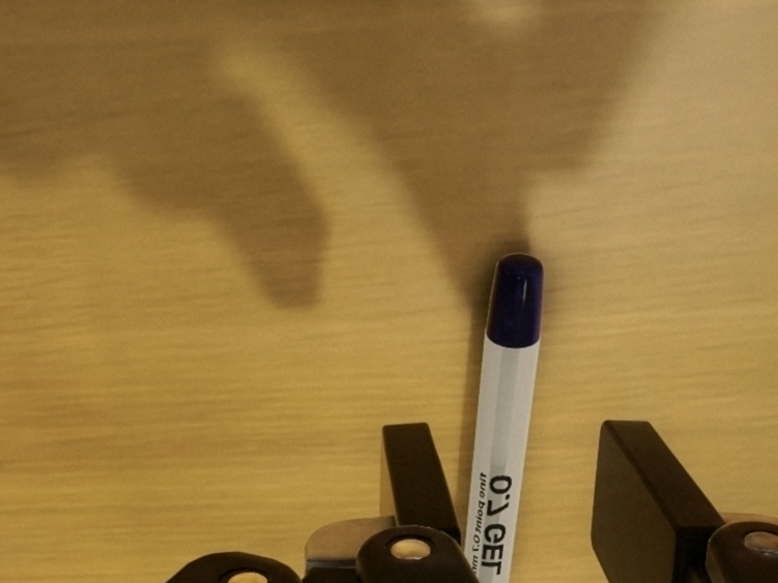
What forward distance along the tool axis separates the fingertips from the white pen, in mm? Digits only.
29
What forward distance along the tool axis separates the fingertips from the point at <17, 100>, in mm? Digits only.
29
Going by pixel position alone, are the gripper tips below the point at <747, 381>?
yes
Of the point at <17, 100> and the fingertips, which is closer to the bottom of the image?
the fingertips
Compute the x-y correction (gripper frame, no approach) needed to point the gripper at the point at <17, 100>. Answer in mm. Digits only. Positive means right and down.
(-76, -53)
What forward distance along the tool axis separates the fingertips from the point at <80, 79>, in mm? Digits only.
28
